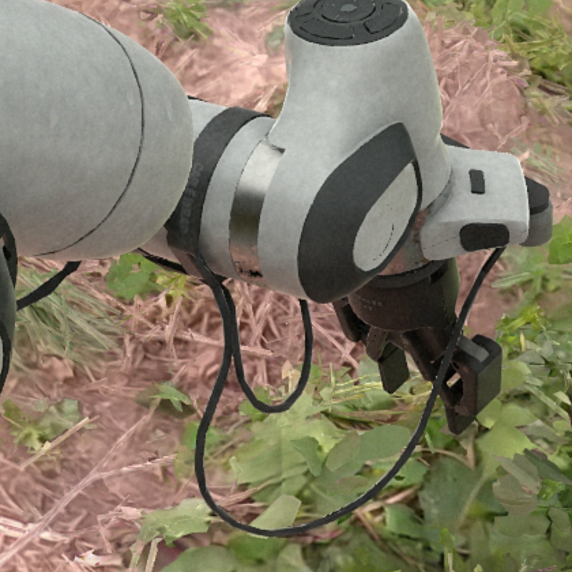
By my estimate, the green leaf at <523, 500> is 1.48 metres from the camera.
By my estimate, the surface at <387, 441> is 1.61 metres from the camera.
By my estimate, the surface at <319, 488> is 1.65 metres from the camera.
By my estimate, the surface at <410, 285> is 1.10 metres from the camera.
By my estimate, the surface at <293, 82> is 0.97 metres from the camera.
